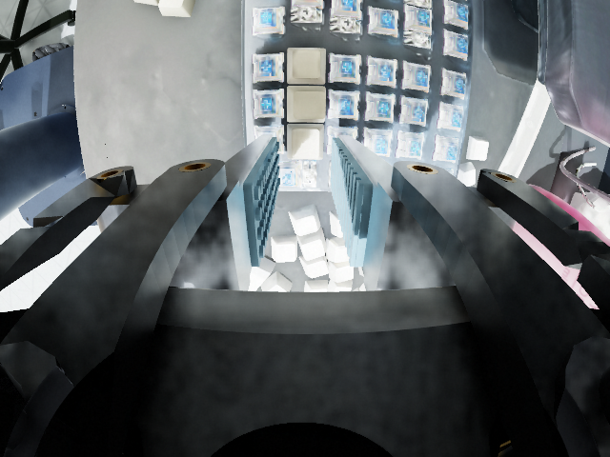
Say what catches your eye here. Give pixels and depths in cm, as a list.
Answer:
- small keycap (303,62): 10.5 cm

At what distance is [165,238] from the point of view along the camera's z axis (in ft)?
0.077

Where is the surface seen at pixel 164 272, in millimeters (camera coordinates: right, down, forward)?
(-13, 4, 23)

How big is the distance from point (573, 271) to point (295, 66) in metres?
0.235

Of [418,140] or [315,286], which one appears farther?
[315,286]

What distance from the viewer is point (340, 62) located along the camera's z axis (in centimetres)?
11.4

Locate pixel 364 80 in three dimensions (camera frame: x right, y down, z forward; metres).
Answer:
(0.031, -0.076, 0.124)

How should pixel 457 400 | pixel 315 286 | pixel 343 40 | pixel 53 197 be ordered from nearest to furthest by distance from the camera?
pixel 457 400 → pixel 343 40 → pixel 315 286 → pixel 53 197

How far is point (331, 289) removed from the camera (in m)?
0.214

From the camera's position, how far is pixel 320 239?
0.183 metres

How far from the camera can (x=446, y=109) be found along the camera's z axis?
124mm

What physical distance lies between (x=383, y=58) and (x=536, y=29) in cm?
16.9

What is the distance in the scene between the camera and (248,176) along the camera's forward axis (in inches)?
2.37

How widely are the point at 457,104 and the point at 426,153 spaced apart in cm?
3.6

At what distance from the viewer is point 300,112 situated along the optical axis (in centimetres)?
11.5

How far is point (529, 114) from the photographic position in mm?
165

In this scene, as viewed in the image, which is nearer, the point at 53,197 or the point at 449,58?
the point at 449,58

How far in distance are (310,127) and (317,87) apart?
0.020 m
